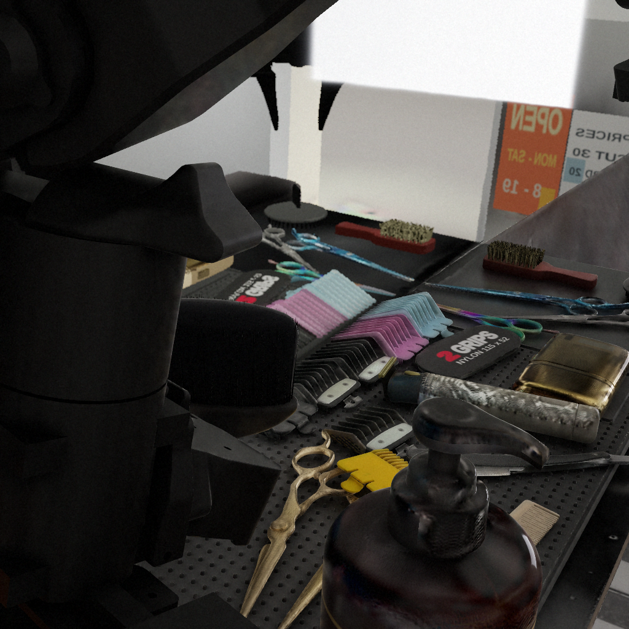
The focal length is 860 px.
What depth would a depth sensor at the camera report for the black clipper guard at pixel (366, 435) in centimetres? 59.0
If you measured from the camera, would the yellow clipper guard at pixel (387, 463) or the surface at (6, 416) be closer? surface at (6, 416)
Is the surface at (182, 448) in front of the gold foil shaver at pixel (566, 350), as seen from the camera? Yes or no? yes
